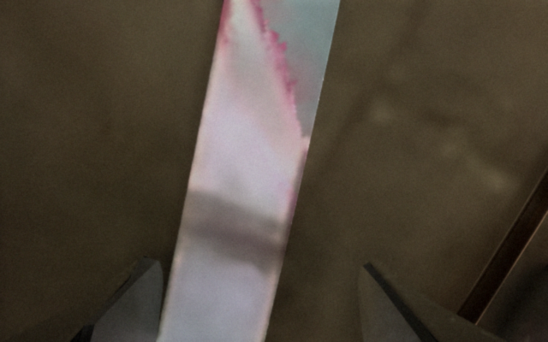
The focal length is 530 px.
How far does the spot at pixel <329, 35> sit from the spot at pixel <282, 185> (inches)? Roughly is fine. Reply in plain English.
The distance from the spot at pixel <282, 185> to the spot at pixel <329, 35> is 2 inches.
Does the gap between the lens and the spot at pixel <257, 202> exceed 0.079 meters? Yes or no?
yes
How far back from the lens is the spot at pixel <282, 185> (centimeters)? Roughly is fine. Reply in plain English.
The estimated depth of the spot at pixel <282, 185> from the camera is 16 centimeters.
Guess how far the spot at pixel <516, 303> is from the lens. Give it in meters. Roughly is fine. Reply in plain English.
Relative to the camera, the spot at pixel <516, 303> sits at a depth of 0.16 meters.
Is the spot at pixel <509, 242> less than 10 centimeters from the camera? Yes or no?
no
